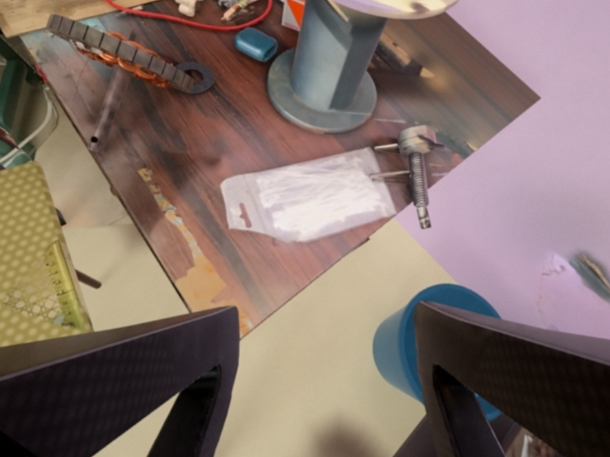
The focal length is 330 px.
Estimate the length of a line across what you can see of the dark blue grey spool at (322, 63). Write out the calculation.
Actual size ≈ 13.0 cm
Edges: (287, 50), (374, 84)
Size in pixels = sqrt((374 - 287)^2 + (84 - 50)^2) = 93 px
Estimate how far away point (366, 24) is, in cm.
31.5
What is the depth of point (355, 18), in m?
0.307
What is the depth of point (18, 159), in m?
1.010
